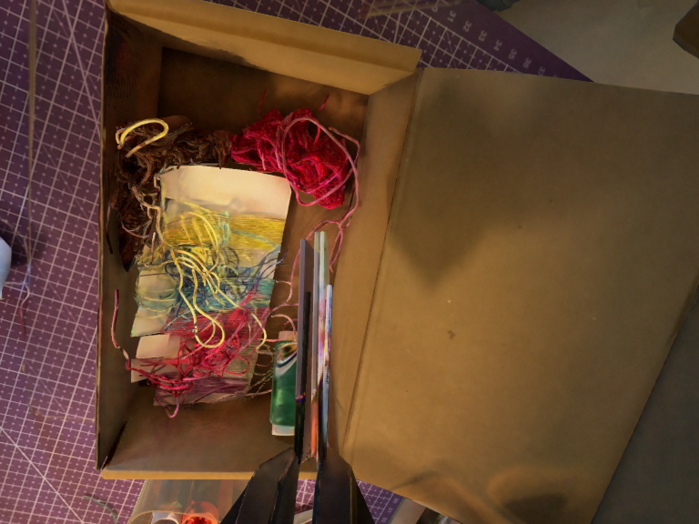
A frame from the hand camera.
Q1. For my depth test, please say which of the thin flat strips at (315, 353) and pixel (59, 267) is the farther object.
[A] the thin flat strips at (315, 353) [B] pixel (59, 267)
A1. [B]

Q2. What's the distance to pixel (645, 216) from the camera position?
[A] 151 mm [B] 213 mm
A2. [A]

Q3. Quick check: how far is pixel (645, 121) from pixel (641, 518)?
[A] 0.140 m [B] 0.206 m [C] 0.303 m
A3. [A]

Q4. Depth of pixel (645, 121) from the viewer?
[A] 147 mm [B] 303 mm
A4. [A]

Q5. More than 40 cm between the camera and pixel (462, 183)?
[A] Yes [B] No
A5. [B]

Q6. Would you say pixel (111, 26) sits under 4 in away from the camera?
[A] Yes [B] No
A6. [B]

